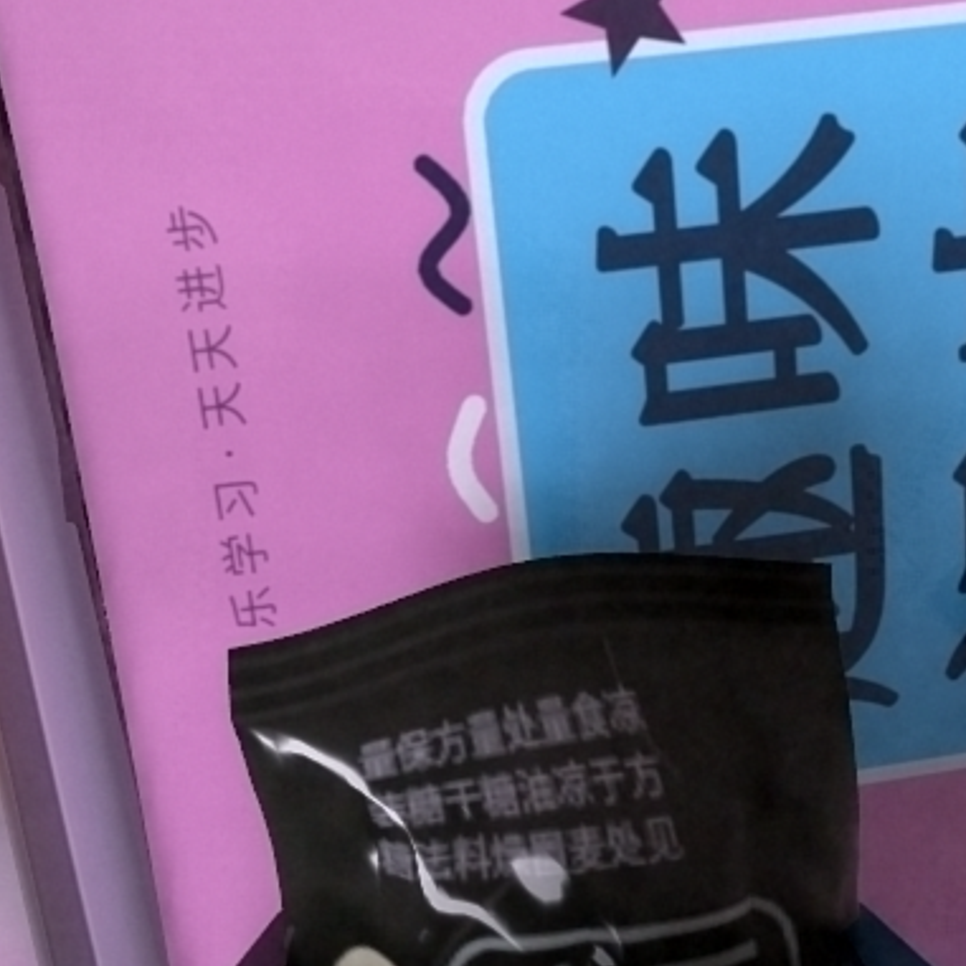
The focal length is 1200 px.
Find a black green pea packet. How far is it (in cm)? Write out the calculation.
Location: (579, 939)
Edge pixels: (283, 939), (841, 939)
Apparent size = 841 - 283 = 558 px
True size ≈ 4.2 cm
Depth = focal length × true size / apparent size = 1200 × 4.2 / 558 = 9.0 cm
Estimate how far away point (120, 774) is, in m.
0.177
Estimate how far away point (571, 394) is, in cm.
16.6
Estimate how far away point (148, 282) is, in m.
0.157
